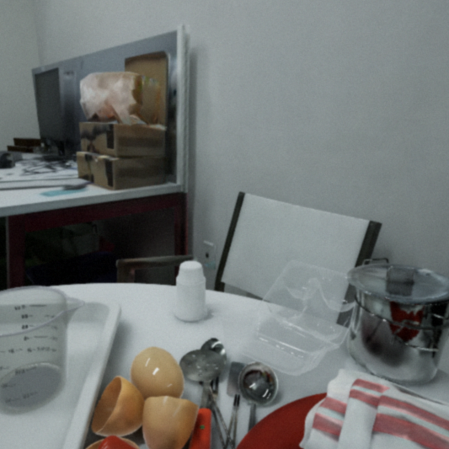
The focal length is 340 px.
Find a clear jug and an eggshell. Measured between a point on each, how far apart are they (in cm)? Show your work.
Clear jug: pixel (15, 343), depth ~ 26.4 cm
Eggshell: pixel (157, 419), depth ~ 25.5 cm
Offset in the image plane ~ 12.3 cm
Depth offset = 26.4 - 25.5 = 0.9 cm
Total distance = sqrt(offset in the image plane**2 + depth offset**2) = sqrt(12.3**2 + 0.9**2) = 12.3 cm
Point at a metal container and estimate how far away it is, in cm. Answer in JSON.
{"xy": [392, 310], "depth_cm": 32.9}
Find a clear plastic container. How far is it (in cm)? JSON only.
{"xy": [310, 324], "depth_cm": 42.7}
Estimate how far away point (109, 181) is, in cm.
125.9
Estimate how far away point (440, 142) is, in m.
0.749
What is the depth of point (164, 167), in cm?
134.4
